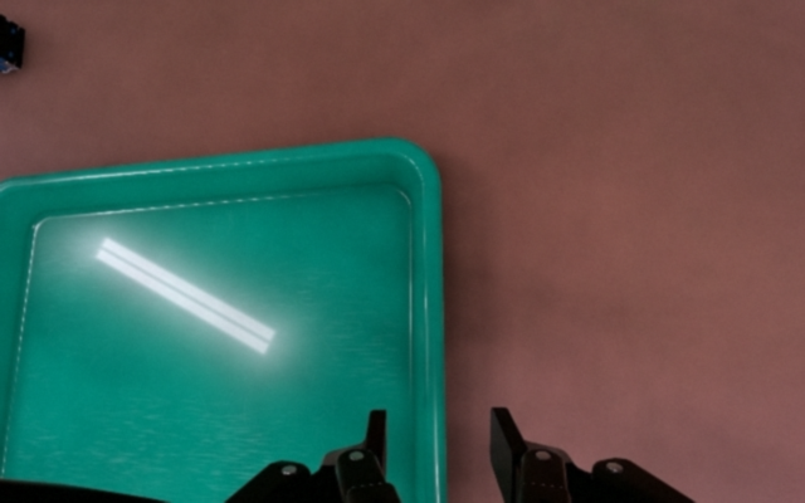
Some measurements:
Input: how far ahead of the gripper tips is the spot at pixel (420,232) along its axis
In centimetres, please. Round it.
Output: Close to 10 centimetres.
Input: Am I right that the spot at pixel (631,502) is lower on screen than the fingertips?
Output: Yes.
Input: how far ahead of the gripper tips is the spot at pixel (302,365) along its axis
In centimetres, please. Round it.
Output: Close to 11 centimetres.
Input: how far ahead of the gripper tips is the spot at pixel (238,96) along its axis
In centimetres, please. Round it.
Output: Close to 18 centimetres.
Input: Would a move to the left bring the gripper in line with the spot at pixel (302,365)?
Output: yes
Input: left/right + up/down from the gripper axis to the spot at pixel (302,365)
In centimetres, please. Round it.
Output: Move 7 centimetres to the left and 1 centimetre down.
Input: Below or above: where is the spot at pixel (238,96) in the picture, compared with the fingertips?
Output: The spot at pixel (238,96) appears above the fingertips in the picture.
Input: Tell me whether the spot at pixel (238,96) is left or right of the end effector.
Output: Confirmed: left.
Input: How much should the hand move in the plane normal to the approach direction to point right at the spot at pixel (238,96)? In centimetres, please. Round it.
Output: The alignment correction needed for the spot at pixel (238,96) in gripper coordinates is 13 centimetres to the left and 16 centimetres up.
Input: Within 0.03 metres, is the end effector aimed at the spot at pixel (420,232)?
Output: no
